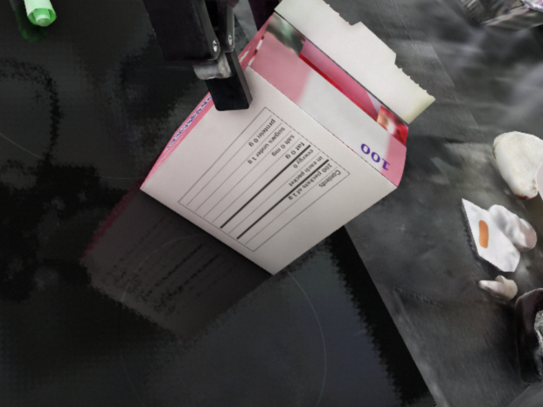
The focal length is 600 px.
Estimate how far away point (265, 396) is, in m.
0.428
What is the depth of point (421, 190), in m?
0.702
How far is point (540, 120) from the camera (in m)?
1.072
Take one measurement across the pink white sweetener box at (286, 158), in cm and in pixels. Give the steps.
Actual size ≈ 19.0 cm
Edge pixels: (220, 241), (381, 41)
Size in pixels = √((381 − 220)² + (241 − 41)²) = 257 px
